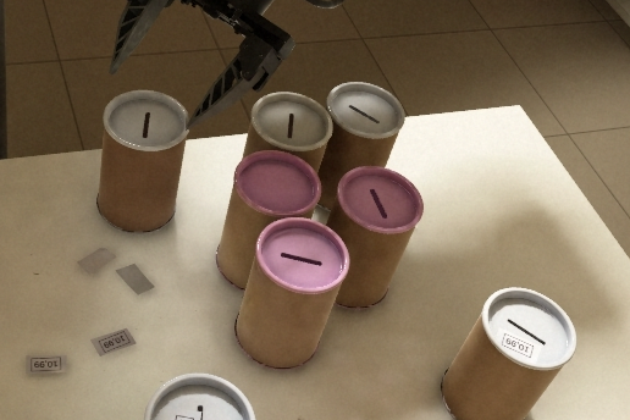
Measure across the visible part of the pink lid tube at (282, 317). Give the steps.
Physical span ~ 6.8 cm
Opposite edges: (241, 303), (322, 332)
Apparent span = sqrt((322 - 241)**2 + (332 - 303)**2) = 86 px
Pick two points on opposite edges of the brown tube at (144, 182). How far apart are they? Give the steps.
Physical span ~ 6.8 cm
Opposite edges: (100, 177), (177, 187)
Apparent span = sqrt((177 - 100)**2 + (187 - 177)**2) = 78 px
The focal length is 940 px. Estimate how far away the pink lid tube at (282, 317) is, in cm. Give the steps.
Distance = focal length * physical span / apparent span = 940 * 6.8 / 86 = 74.3 cm
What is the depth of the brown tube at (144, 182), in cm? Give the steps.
Distance = focal length * physical span / apparent span = 940 * 6.8 / 78 = 81.9 cm
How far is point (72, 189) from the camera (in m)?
0.861
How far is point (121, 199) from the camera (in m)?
0.809
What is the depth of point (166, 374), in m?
0.744
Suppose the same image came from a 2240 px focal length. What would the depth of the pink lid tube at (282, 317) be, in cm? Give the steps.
Distance = focal length * physical span / apparent span = 2240 * 6.8 / 86 = 177.1 cm
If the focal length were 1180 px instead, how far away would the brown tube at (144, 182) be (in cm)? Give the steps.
Distance = focal length * physical span / apparent span = 1180 * 6.8 / 78 = 102.9 cm
